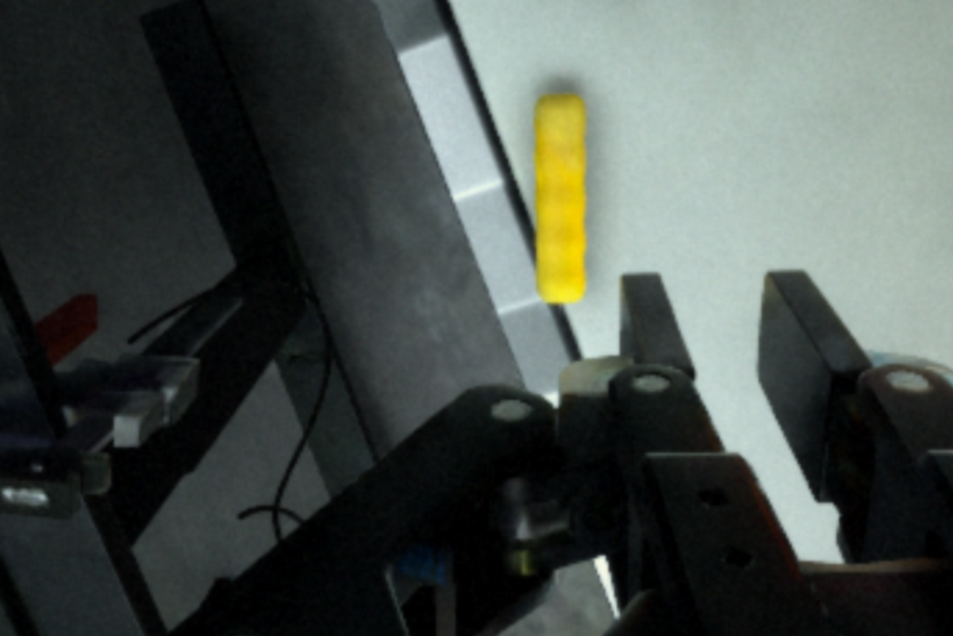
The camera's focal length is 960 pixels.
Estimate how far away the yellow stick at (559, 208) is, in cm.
24.9
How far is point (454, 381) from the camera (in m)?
1.208
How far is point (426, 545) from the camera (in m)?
0.101
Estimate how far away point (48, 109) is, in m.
1.151
